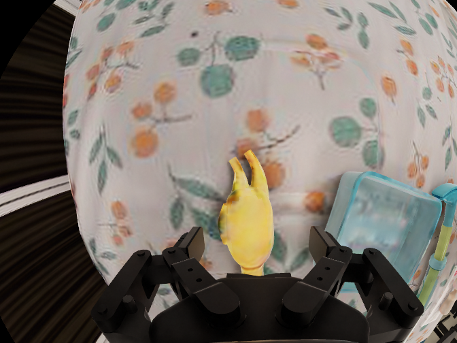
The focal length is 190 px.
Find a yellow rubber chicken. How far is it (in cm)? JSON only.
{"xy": [254, 232], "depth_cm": 14.3}
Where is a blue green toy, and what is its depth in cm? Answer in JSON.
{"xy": [430, 273], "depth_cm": 18.6}
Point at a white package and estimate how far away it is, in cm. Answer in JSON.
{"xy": [431, 317], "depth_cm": 24.3}
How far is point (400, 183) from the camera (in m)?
0.13
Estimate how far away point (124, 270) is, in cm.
7.9
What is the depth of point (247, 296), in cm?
7.1
